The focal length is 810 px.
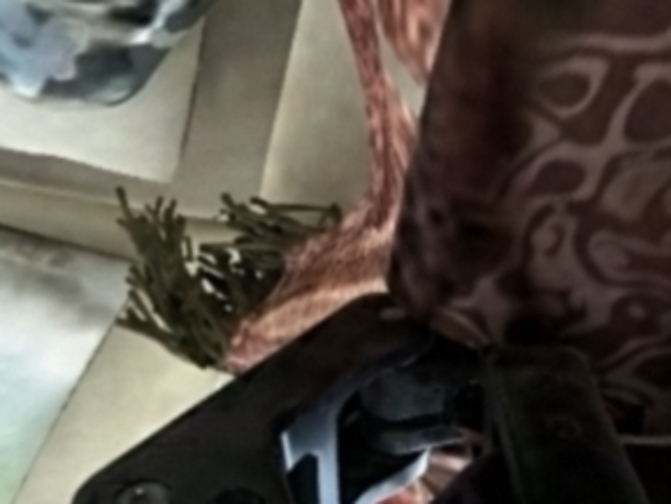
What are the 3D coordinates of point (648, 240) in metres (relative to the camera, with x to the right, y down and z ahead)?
(0.037, -0.001, 0.093)

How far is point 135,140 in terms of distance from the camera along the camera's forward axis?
29.48 inches

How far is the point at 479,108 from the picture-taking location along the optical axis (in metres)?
0.088

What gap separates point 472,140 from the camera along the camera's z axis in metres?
0.091

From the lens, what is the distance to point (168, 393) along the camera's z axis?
109.5 cm

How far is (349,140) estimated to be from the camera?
509 mm

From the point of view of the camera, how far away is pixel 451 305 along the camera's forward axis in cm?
10.9

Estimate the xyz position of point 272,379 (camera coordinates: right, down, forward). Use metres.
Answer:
(-0.008, 0.016, 0.106)

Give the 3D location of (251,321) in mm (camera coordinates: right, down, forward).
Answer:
(-38, 31, 375)

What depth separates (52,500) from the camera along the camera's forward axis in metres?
1.166

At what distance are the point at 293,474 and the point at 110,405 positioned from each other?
1.031m

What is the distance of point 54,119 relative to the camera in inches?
28.51

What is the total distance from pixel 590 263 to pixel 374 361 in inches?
1.29

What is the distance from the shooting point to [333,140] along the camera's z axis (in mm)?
522

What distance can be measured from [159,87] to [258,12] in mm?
154
